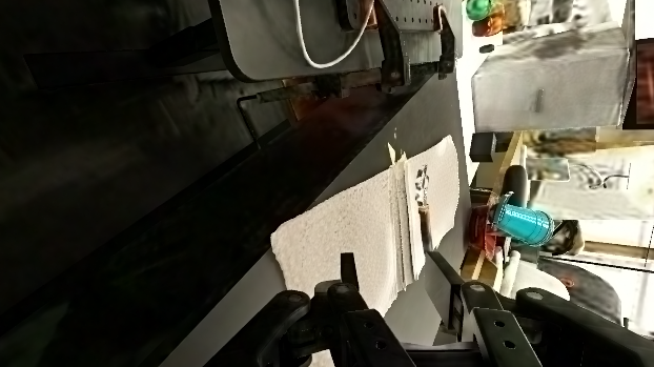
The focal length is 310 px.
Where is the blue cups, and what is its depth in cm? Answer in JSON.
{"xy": [535, 223], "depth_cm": 77.7}
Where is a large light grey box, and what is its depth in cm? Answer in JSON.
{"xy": [503, 87], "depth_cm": 105.7}
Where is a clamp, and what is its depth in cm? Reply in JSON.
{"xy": [399, 76], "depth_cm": 35.2}
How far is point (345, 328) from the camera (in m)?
0.095
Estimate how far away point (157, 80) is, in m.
0.892
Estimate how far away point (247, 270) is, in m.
0.264
